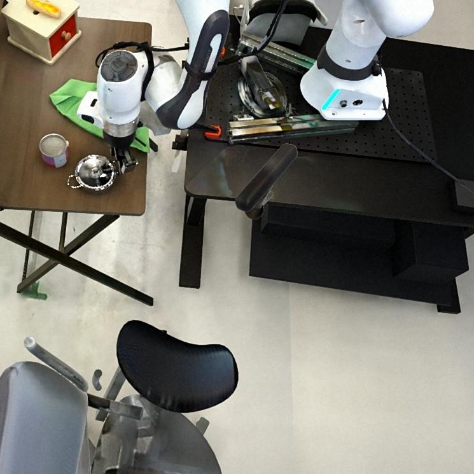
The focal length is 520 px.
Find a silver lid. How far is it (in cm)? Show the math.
Pixel: (100, 166)
Edge pixels: (75, 172), (115, 172)
Apparent size = 115 - 75 = 40 px
Real size ≈ 9.8 cm
Depth = focal length × real size / apparent size = 520 × 9.8 / 40 = 127.4 cm
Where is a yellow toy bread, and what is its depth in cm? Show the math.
Pixel: (42, 4)
Edge pixels: (26, 0), (60, 14)
Apparent size = √((60 - 26)² + (14 - 0)²) = 37 px
Real size ≈ 9.8 cm
Depth = focal length × real size / apparent size = 520 × 9.8 / 37 = 137.7 cm
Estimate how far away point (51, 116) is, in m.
1.370
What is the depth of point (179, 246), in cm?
201.8
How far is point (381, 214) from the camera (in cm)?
126.6
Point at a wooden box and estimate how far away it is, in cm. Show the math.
Pixel: (32, 26)
Edge pixels: (9, 3), (75, 40)
Apparent size = √((75 - 9)² + (40 - 3)²) = 76 px
Real size ≈ 19.7 cm
Depth = focal length × real size / apparent size = 520 × 19.7 / 76 = 134.8 cm
